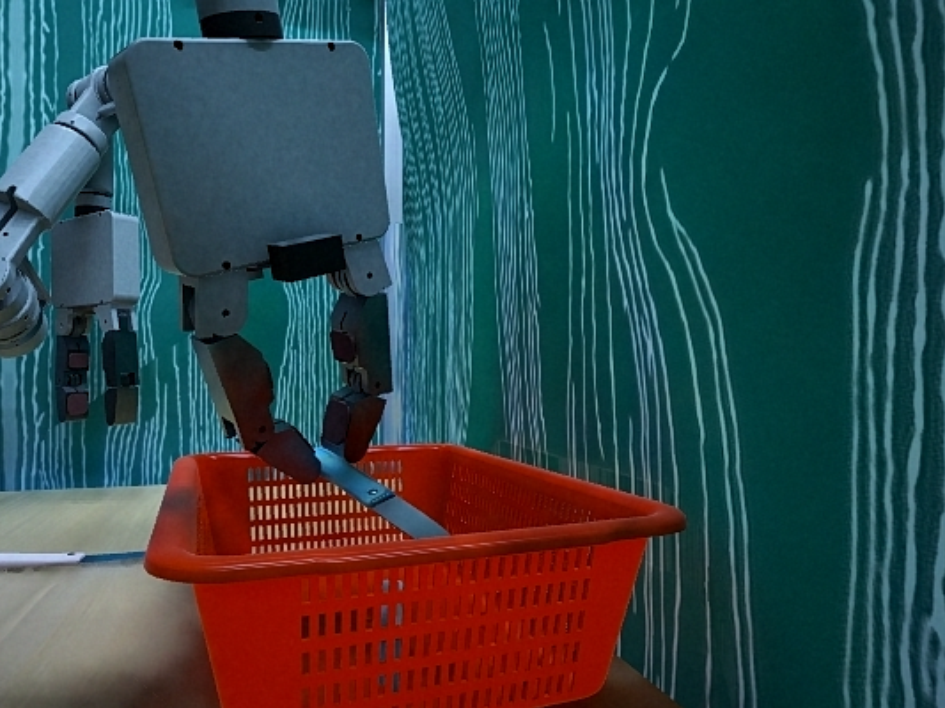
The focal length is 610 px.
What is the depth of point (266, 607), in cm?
25.4
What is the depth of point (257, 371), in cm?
39.0
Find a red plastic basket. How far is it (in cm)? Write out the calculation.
Pixel: (504, 613)
Edges: (152, 576), (636, 576)
Size in pixels = 636 − 152 = 484 px
Physical size ≈ 23.0 cm
Depth = focal length × physical size / size in pixels = 610 × 23.0 / 484 = 29.0 cm
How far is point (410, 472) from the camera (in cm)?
60.4
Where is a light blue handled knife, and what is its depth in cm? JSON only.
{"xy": [339, 471], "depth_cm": 43.1}
